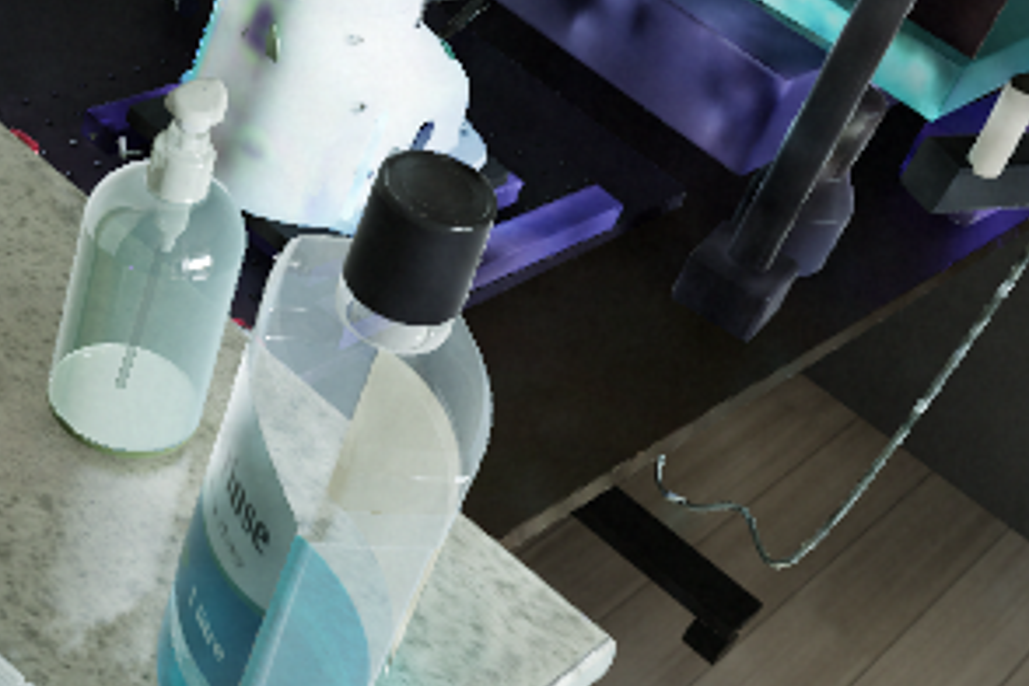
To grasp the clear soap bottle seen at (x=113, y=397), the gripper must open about 7 cm.
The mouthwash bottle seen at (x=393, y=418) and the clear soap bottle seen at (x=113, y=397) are 25 cm apart.
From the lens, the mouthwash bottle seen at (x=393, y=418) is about 56 cm away.
